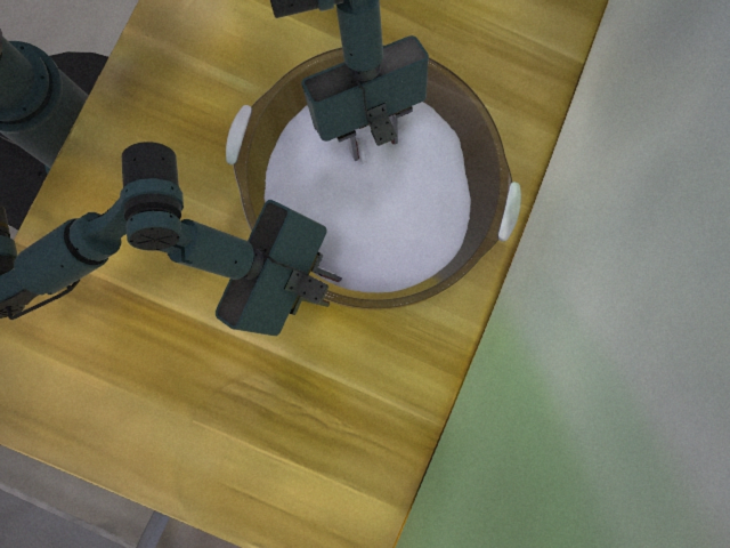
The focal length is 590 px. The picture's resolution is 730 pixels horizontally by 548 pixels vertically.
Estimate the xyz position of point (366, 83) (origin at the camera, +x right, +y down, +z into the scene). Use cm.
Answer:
(0.2, -22.6, 70.9)

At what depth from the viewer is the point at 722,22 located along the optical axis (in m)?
0.685

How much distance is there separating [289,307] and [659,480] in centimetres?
43.6

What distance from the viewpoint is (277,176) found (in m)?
0.866

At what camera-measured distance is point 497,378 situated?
2.763 feet

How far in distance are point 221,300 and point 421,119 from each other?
0.392m

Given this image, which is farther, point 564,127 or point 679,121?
point 564,127

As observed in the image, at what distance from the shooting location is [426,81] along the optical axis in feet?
2.467

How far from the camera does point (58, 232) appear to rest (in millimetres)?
624

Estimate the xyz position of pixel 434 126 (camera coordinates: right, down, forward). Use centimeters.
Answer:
(10.1, -21.6, 86.9)

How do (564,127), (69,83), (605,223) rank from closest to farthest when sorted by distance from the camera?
(605,223) < (564,127) < (69,83)

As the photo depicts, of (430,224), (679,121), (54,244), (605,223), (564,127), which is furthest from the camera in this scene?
(564,127)

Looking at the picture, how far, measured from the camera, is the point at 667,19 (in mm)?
809

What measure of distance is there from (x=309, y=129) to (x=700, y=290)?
553 millimetres

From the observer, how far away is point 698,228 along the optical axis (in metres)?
0.581

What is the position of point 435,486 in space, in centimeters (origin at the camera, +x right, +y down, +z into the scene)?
(10.3, 31.3, 87.5)

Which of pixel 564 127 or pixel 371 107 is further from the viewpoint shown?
pixel 564 127

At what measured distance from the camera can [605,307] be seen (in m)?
0.675

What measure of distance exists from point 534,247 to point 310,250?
0.377 meters

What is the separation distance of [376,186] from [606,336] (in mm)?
384

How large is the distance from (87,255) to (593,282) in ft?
1.890

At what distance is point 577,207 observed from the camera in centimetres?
83.7

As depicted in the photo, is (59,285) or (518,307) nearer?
(59,285)
